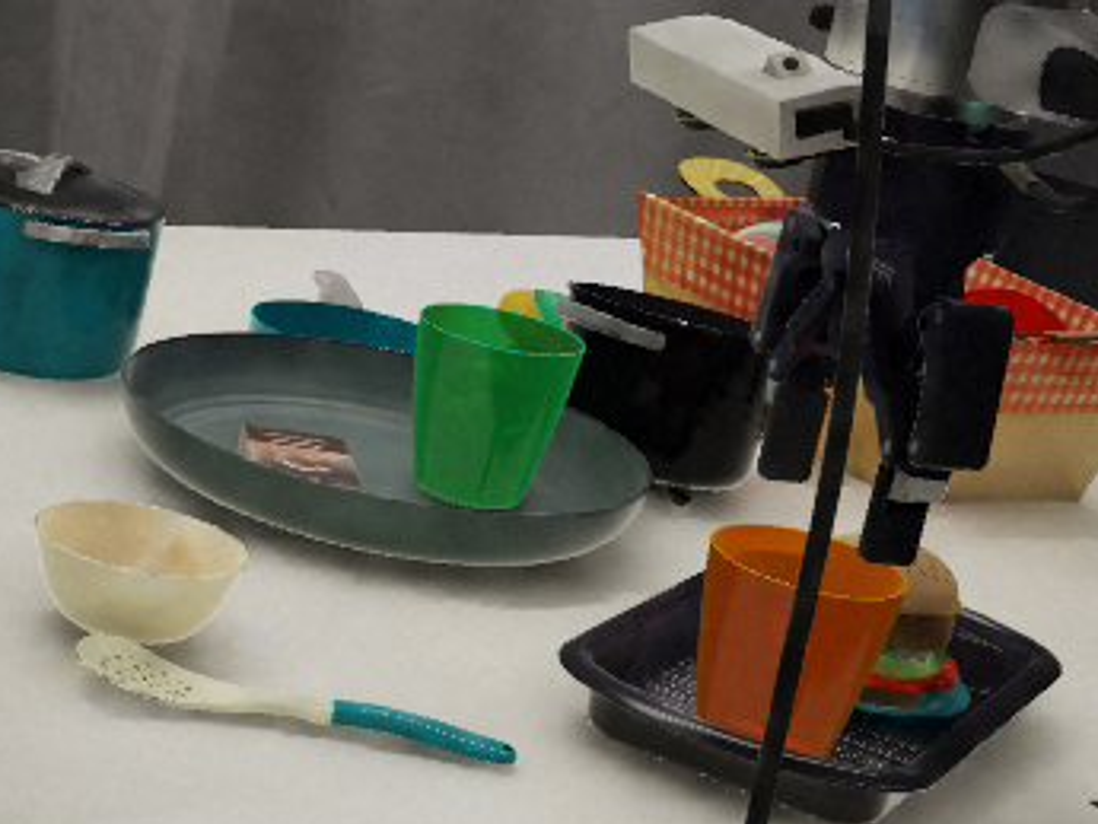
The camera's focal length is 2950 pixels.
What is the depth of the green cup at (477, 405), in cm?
134.5
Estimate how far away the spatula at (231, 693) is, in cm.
107.1
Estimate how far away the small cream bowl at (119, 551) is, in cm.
109.3
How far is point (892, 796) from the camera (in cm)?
110.7
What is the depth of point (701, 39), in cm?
105.9
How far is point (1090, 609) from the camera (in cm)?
144.5
